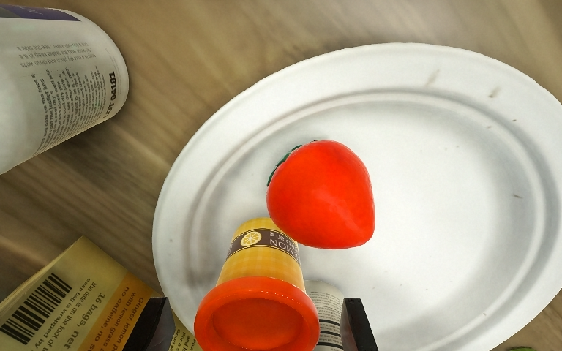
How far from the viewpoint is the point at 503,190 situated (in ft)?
0.48

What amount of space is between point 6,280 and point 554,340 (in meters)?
0.37

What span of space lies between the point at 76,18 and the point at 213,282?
141 mm

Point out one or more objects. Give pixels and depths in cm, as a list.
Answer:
- red toy strawberry [329, 178]: 10.4 cm

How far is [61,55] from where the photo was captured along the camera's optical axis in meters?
0.09

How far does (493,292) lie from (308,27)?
180 mm

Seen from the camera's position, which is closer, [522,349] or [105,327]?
[105,327]

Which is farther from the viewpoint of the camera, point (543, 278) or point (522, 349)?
point (522, 349)

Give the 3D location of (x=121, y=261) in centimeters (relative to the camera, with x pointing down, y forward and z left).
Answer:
(5.2, 17.4, 9.6)

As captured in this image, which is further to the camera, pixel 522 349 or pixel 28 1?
pixel 522 349

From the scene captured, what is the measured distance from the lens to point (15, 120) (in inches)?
2.81

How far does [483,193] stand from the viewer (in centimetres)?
15.0

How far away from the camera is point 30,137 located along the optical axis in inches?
3.08

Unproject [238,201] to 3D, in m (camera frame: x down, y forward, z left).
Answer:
(0.014, 0.152, 0.023)

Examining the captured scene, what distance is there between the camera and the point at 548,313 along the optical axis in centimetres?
19.4

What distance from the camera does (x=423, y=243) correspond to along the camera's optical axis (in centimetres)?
16.5

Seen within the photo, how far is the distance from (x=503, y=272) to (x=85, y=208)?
23.7cm

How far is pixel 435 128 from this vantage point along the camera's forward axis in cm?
13.4
